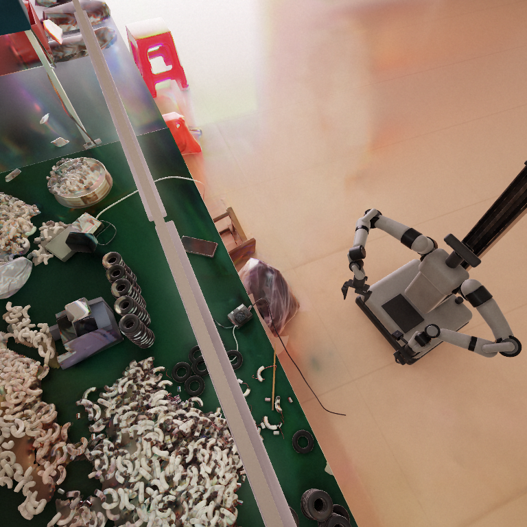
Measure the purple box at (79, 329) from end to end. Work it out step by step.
True size ≈ 20.4 cm
Opposite edges: (61, 338), (113, 313)
Size in pixels = sqrt((113 - 61)^2 + (338 - 313)^2) = 58 px
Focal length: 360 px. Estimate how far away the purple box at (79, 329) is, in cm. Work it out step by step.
Depth = focal length * true size / size in pixels = 360 * 20.4 / 58 = 126.6 cm
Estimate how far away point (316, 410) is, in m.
1.97
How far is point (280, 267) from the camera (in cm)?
243.3
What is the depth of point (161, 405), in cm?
125.4
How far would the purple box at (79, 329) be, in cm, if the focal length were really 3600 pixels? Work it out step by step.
Depth = focal length * true size / size in pixels = 3600 * 20.4 / 58 = 1266.2 cm
